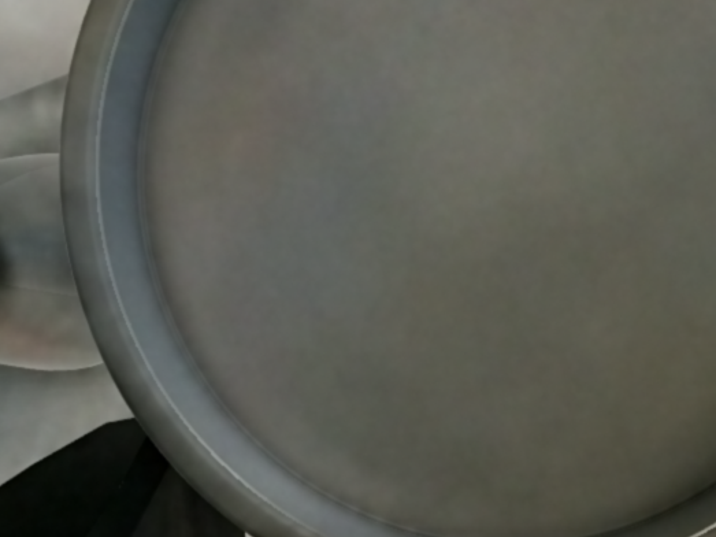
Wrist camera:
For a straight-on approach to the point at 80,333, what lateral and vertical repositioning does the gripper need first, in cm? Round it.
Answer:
Approximately 5 centimetres to the left and 1 centimetre up.
